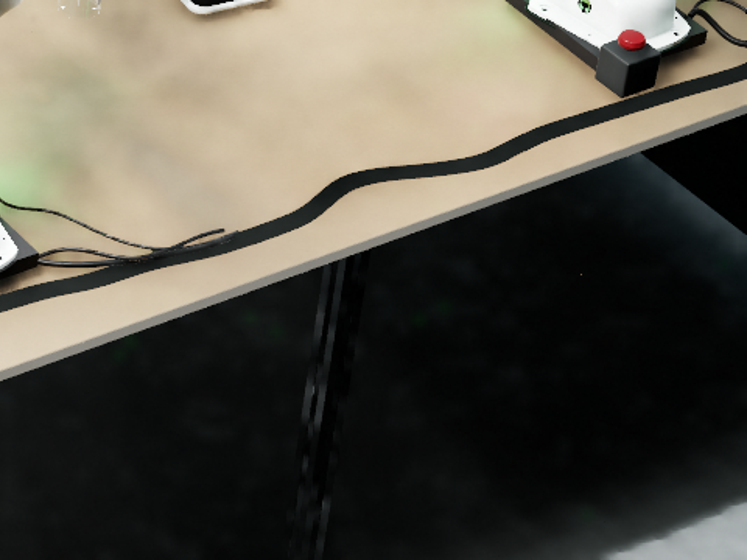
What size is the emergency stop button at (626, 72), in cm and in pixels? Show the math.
Real span ≈ 8.9 cm
Opposite edges: (621, 97), (635, 29)
Span in pixels = √((635 - 621)² + (97 - 29)²) = 69 px
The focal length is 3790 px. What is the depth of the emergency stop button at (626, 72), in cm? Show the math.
Depth = focal length · real span / span in pixels = 3790 · 8.9 / 69 = 488.9 cm
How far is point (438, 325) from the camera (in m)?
5.682
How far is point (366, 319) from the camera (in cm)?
567.5
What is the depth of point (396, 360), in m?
5.603
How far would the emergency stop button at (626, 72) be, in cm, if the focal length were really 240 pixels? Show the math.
Depth = focal length · real span / span in pixels = 240 · 8.9 / 69 = 31.0 cm
